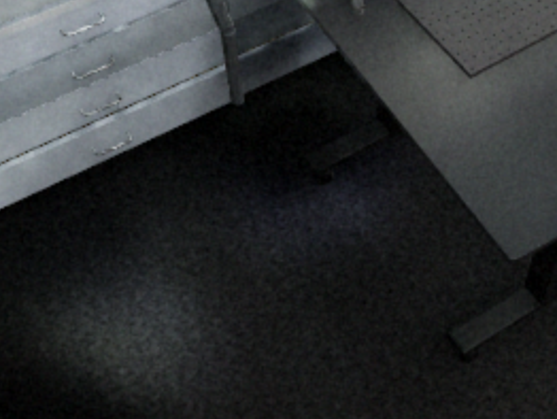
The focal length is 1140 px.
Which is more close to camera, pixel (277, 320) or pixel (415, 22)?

Pixel (415, 22).

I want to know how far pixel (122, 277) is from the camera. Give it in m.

~3.03 metres.

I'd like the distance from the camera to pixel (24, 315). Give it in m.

~2.97 metres.

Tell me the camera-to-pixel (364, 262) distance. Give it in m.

~3.04 metres.

